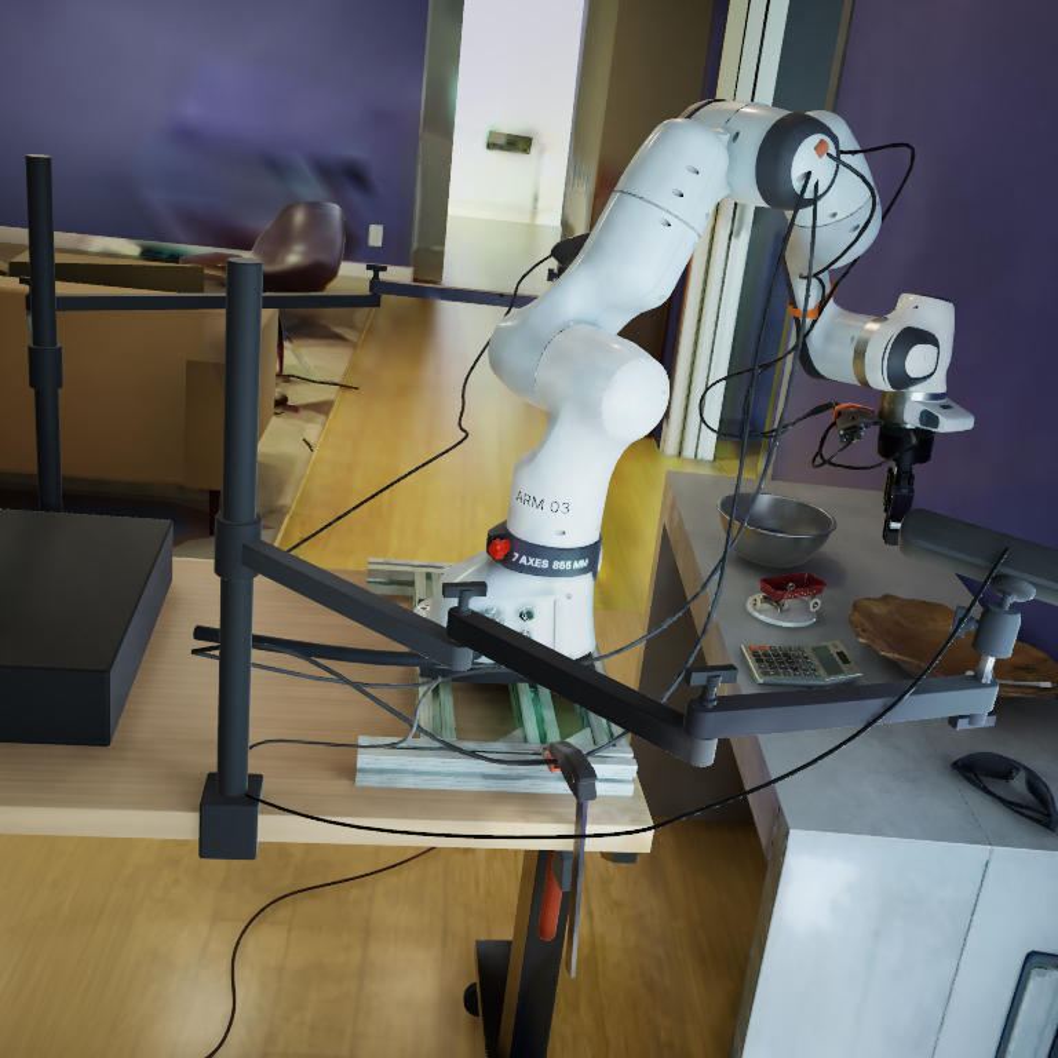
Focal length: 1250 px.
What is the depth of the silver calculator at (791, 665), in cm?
168.6
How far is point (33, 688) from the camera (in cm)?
126.7
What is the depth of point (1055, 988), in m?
1.427
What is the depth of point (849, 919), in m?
1.388
